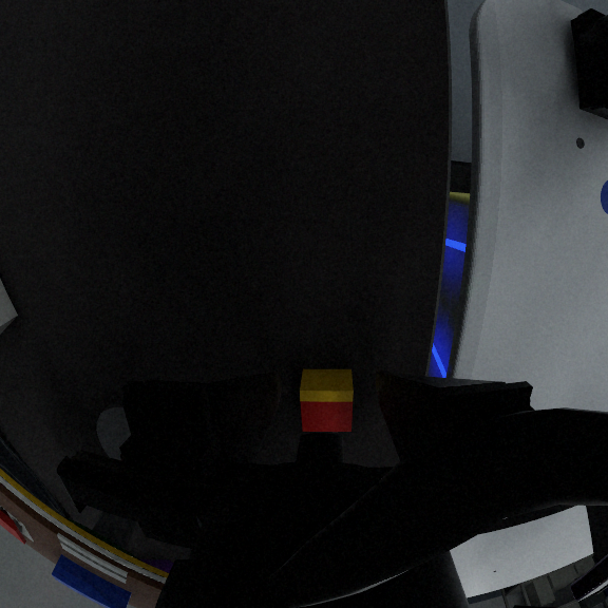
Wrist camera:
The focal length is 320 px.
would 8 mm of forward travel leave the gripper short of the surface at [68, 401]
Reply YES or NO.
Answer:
YES.
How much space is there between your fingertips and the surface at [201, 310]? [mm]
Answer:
Approx. 74 mm.
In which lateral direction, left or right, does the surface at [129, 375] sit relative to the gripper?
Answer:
Left.
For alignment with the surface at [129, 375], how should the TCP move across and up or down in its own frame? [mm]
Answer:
129 mm left and 12 mm down.
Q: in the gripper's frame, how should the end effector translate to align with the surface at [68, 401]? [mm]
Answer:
208 mm left and 46 mm down.
